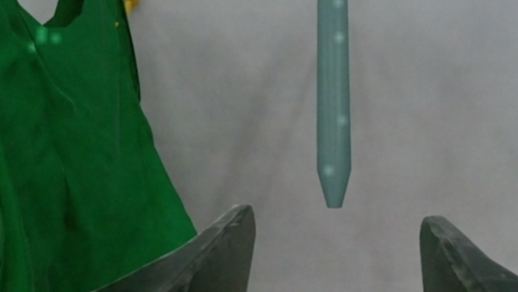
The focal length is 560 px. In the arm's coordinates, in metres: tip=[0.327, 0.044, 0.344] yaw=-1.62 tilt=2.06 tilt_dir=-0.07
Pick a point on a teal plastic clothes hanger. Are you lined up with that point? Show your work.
Teal plastic clothes hanger: pixel (335, 60)
Spot straight below the gripper: below the image
Offset right in the image ~ -0.001 m
Offset up in the image ~ 0.070 m
Image right, in the arm's axes = (cos(yaw), sin(yaw)) = (cos(-1.62), sin(-1.62)) = (-0.049, -0.999)
Image up, in the arm's axes = (-sin(yaw), cos(yaw)) = (0.999, -0.049)
Move = offset right * image right + offset up * image up = -0.001 * (-0.049, -0.999) + 0.070 * (0.999, -0.049) = (0.070, -0.002) m
Goal = tip + move = (0.327, 0.044) + (0.070, -0.002) = (0.397, 0.042) m
Length of the move = sqrt(0.070**2 + (-0.002)**2) = 0.070 m
Lined up (within 0.02 m)? 0.070 >= 0.02, so no
